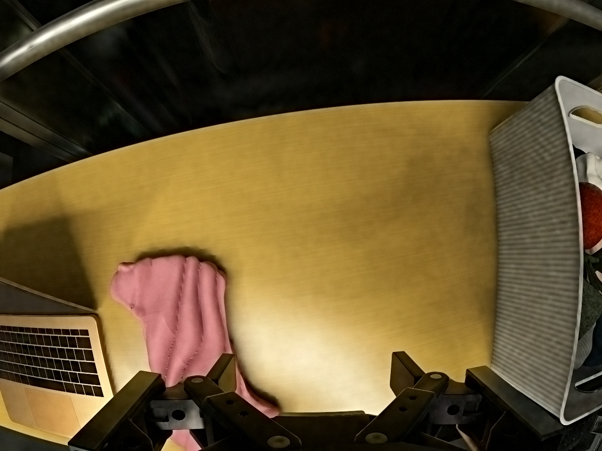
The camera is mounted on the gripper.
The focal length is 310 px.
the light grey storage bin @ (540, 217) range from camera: 0.278 metres
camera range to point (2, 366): 0.322 metres
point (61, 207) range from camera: 0.365 metres
